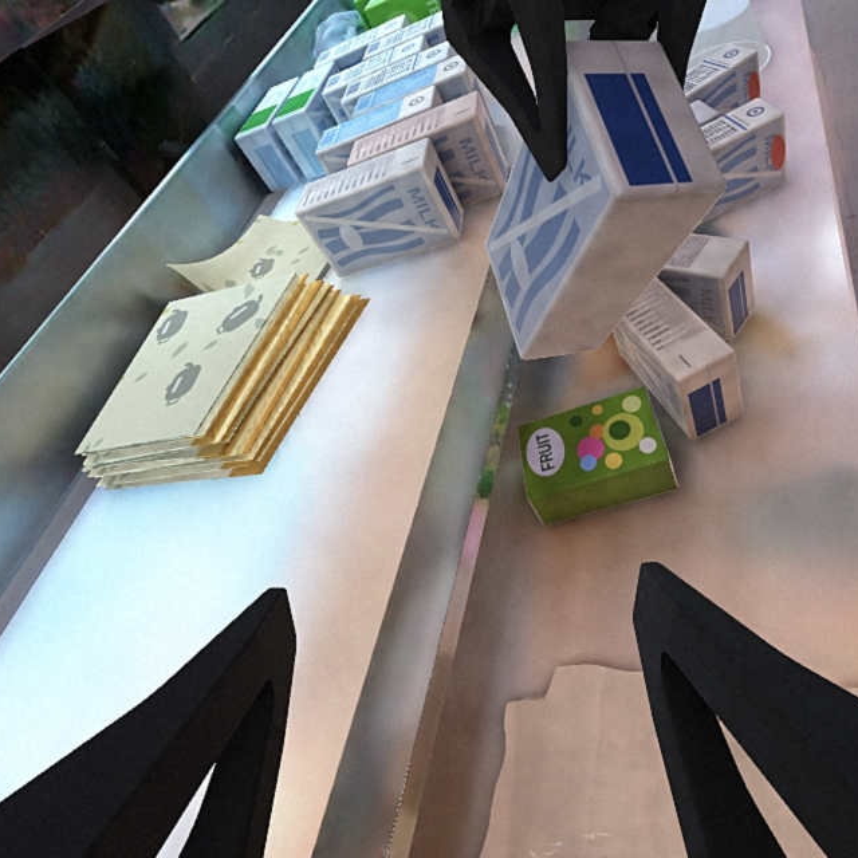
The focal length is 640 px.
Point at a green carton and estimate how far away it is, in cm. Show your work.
Pixel: (577, 467)
Edge pixels: (524, 480), (662, 437)
Size in pixels = sqrt((662 - 524)^2 + (480 - 437)^2) = 145 px
Real size: about 9.1 cm
Distance = focal length * real size / size in pixels = 640 * 9.1 / 145 = 40.2 cm
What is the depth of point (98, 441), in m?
0.424
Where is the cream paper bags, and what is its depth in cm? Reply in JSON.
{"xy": [197, 355], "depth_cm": 44.3}
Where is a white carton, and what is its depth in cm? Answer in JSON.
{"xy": [633, 130], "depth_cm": 19.5}
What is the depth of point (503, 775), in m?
0.340
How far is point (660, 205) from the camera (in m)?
0.195
